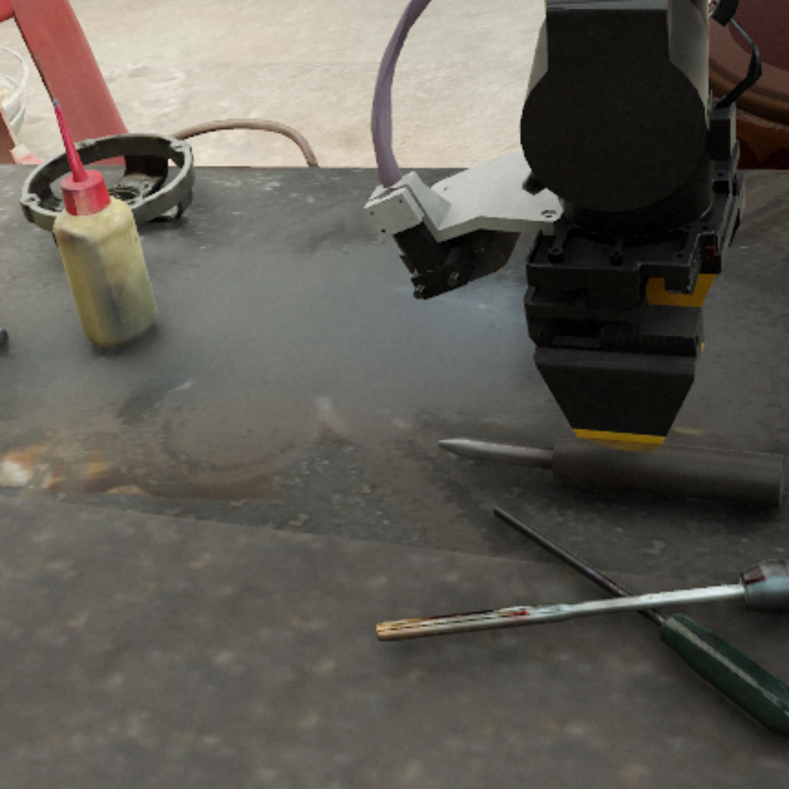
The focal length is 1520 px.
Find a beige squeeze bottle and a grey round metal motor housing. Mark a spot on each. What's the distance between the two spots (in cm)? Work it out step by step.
Beige squeeze bottle: at (121, 304), depth ≈ 80.7 cm
Grey round metal motor housing: at (150, 154), depth ≈ 97.0 cm
Offset across the image ≈ 10.6 cm
Depth offset = 97.0 - 80.7 = 16.3 cm
Straight-line distance = √(offset across the image² + depth offset²) = √(10.6² + 16.3²) = 19.4 cm
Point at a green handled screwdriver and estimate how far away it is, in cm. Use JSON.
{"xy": [786, 722], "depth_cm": 52.7}
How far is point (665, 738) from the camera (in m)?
0.55
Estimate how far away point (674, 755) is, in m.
0.54
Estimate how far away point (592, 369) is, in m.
0.57
